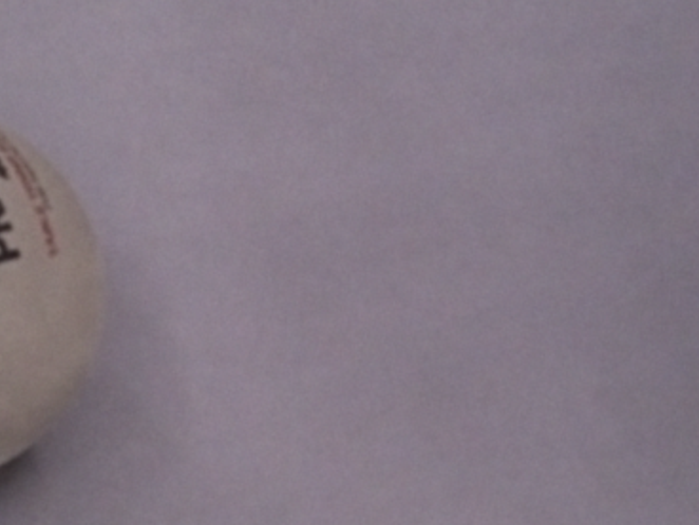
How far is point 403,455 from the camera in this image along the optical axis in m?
0.435

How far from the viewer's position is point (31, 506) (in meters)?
0.426

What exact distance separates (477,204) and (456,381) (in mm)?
30

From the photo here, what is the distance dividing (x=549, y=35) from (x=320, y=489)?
0.084 metres

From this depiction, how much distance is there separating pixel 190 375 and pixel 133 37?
59 millimetres

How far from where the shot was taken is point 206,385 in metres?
0.441

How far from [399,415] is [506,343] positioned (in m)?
0.017

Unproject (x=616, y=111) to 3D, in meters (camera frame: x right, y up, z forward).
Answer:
(0.032, 0.018, 0.480)

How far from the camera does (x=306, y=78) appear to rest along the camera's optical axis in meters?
0.481

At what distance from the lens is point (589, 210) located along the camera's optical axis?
0.467 metres

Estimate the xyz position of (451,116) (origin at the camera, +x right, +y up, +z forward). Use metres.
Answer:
(0.012, 0.017, 0.478)

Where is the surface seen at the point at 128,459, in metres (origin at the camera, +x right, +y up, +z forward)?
(-0.024, -0.021, 0.432)

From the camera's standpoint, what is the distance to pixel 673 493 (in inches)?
17.09

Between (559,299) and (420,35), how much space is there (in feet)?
0.159

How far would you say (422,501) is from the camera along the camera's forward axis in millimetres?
430

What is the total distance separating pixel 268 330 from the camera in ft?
1.471

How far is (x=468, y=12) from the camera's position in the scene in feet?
1.615
